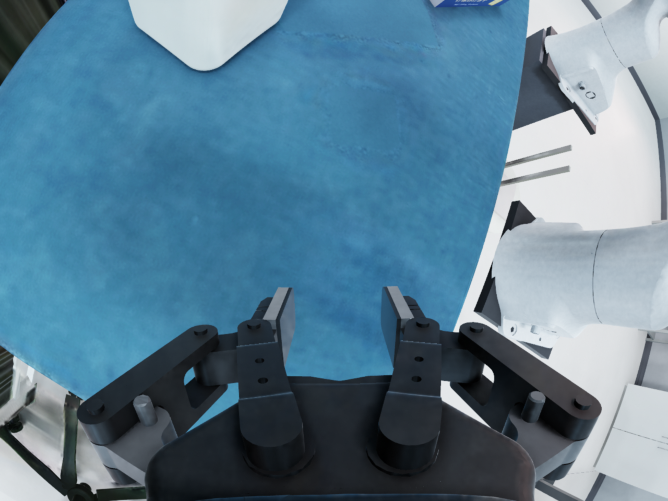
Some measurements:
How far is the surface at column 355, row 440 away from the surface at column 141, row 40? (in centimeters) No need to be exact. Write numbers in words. thirty-eight centimetres
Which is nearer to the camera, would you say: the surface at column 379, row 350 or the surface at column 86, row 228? the surface at column 86, row 228
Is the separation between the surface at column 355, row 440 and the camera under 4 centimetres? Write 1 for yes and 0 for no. 0
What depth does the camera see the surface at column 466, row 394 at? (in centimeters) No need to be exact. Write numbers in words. ten centimetres
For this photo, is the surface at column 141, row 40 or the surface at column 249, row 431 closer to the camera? the surface at column 249, row 431
